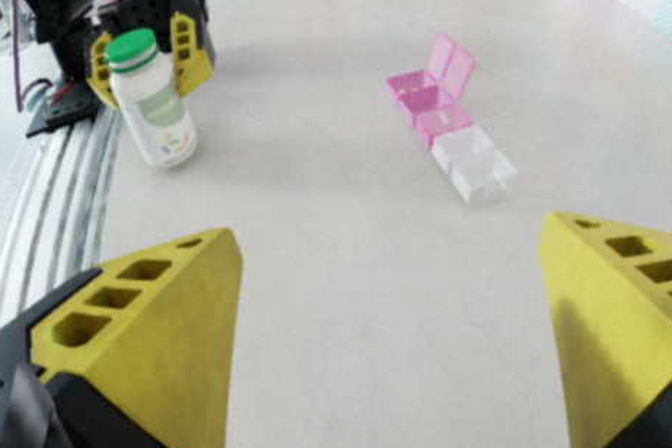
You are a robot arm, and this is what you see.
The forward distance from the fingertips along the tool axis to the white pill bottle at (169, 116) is 18.2 cm.
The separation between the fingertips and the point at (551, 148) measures 26.1 cm.
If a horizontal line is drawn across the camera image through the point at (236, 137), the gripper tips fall below it.
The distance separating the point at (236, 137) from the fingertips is 27.4 cm.
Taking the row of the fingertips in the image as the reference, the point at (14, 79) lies above it.
